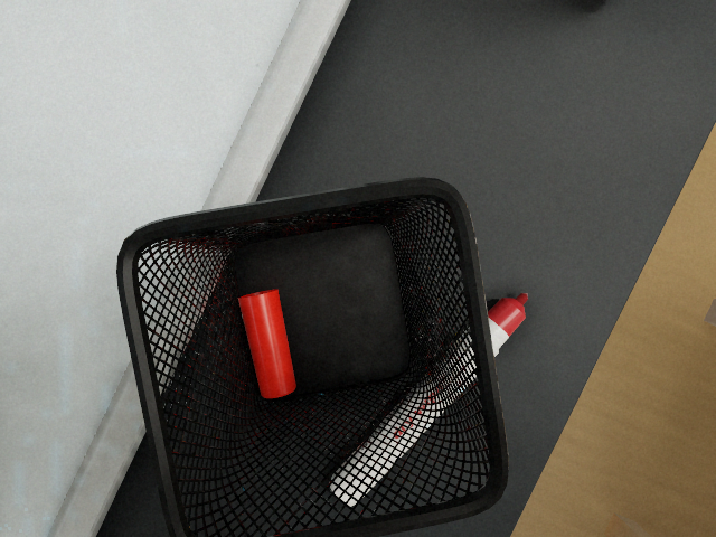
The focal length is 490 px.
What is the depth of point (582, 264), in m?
0.225
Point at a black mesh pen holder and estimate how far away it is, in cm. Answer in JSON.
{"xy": [336, 281], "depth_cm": 21.6}
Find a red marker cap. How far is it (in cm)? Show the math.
Location: (269, 364)
Edges: (257, 292), (278, 396)
Size in the image = √((278 - 257)² + (396 - 292)²) = 106 px
True size ≈ 4.6 cm
Depth = focal length × true size / size in the image = 490 × 4.6 / 106 = 21.3 cm
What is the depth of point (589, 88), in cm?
22.0
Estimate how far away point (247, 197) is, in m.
0.200
